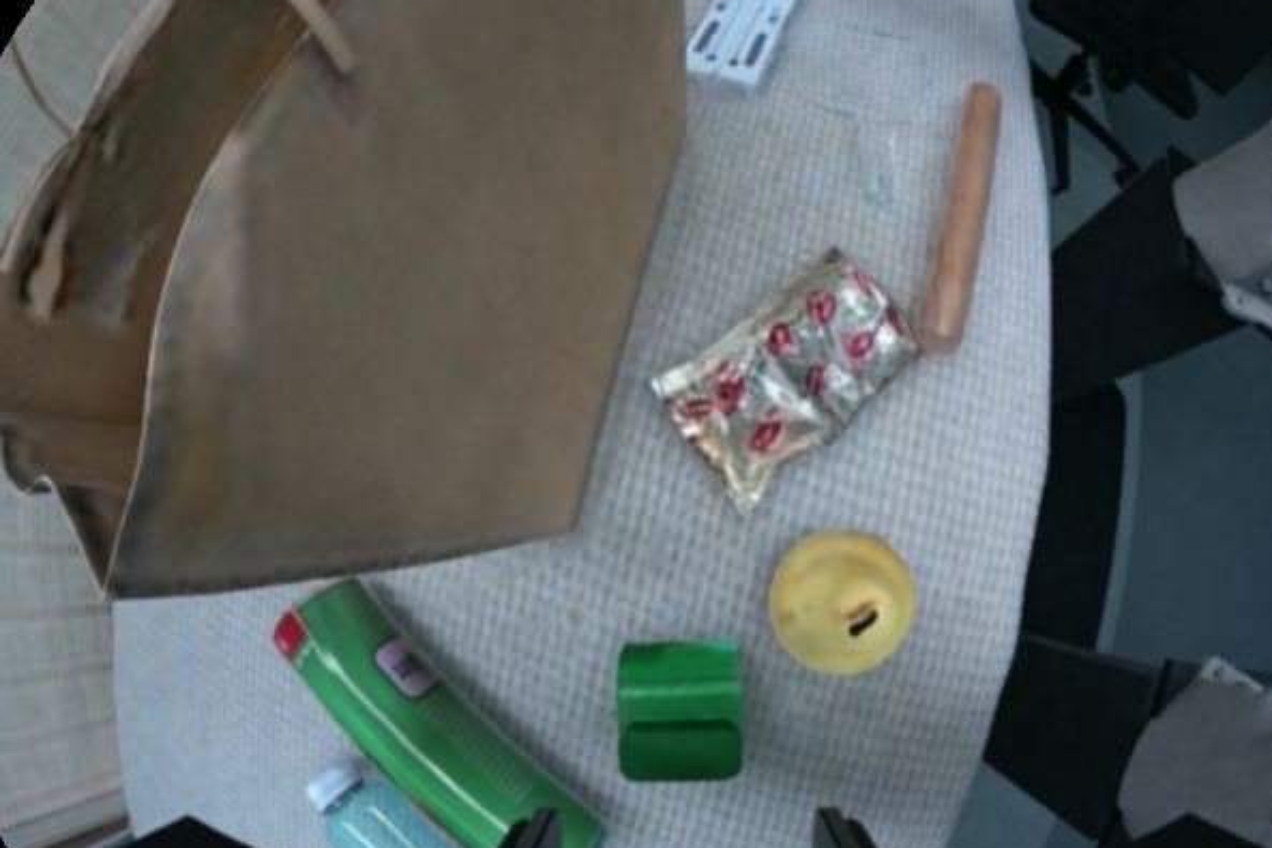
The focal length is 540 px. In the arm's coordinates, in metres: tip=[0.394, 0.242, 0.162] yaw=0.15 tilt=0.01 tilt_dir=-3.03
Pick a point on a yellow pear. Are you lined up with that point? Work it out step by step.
Yellow pear: at (841, 630)
Spot straight below the gripper: (688, 748)
Error right in the picture ≈ 0.063 m
Error up in the picture ≈ 0.063 m
Picture right, in the arm's axes = (cos(yaw), sin(yaw)) = (cos(0.15), sin(0.15)) = (0.989, 0.149)
Picture up, in the arm's axes = (-sin(yaw), cos(yaw)) = (-0.149, 0.989)
Move = error right × picture right + error up × picture up = 0.063 × (0.989, 0.149) + 0.063 × (-0.149, 0.989) = (0.053, 0.072) m
New position = tip + move = (0.394, 0.242) + (0.053, 0.072) = (0.447, 0.314) m
Length of the move = √(0.053² + 0.072²) = 0.089 m
Lined up (within 0.02 m)? 0.089 ≥ 0.02, so no
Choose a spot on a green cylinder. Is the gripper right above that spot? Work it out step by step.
Green cylinder: at (693, 696)
Spot straight below the gripper: (688, 748)
Error right in the picture ≈ 0.003 m
Error up in the picture ≈ 0.022 m
Picture right, in the arm's axes = (cos(yaw), sin(yaw)) = (cos(0.15), sin(0.15)) = (0.989, 0.149)
Picture up, in the arm's axes = (-sin(yaw), cos(yaw)) = (-0.149, 0.989)
Move = error right × picture right + error up × picture up = 0.003 × (0.989, 0.149) + 0.022 × (-0.149, 0.989) = (0.000, 0.022) m
New position = tip + move = (0.394, 0.242) + (0.000, 0.022) = (0.394, 0.264) m
Length of the move = √(0.000² + 0.022²) = 0.022 m
Lined up (within 0.02 m)? 0.022 ≥ 0.02, so no
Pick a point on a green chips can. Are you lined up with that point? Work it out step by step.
Green chips can: at (339, 655)
Spot straight below the gripper: (688, 748)
Error right in the picture ≈ -0.179 m
Error up in the picture ≈ 0.034 m
Picture right, in the arm's axes = (cos(yaw), sin(yaw)) = (cos(0.15), sin(0.15)) = (0.989, 0.149)
Picture up, in the arm's axes = (-sin(yaw), cos(yaw)) = (-0.149, 0.989)
Move = error right × picture right + error up × picture up = -0.179 × (0.989, 0.149) + 0.034 × (-0.149, 0.989) = (-0.182, 0.007) m
New position = tip + move = (0.394, 0.242) + (-0.182, 0.007) = (0.212, 0.249) m
Length of the move = √((-0.182)² + 0.007²) = 0.182 m
Lined up (within 0.02 m)? 0.182 ≥ 0.02, so no
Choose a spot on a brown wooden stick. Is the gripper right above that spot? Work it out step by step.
Brown wooden stick: at (949, 318)
Spot straight below the gripper: (688, 748)
Error right in the picture ≈ 0.153 m
Error up in the picture ≈ 0.223 m
Picture right, in the arm's axes = (cos(yaw), sin(yaw)) = (cos(0.15), sin(0.15)) = (0.989, 0.149)
Picture up, in the arm's axes = (-sin(yaw), cos(yaw)) = (-0.149, 0.989)
Move = error right × picture right + error up × picture up = 0.153 × (0.989, 0.149) + 0.223 × (-0.149, 0.989) = (0.118, 0.243) m
New position = tip + move = (0.394, 0.242) + (0.118, 0.243) = (0.512, 0.485) m
Length of the move = √(0.118² + 0.243²) = 0.270 m
Lined up (within 0.02 m)? 0.270 ≥ 0.02, so no
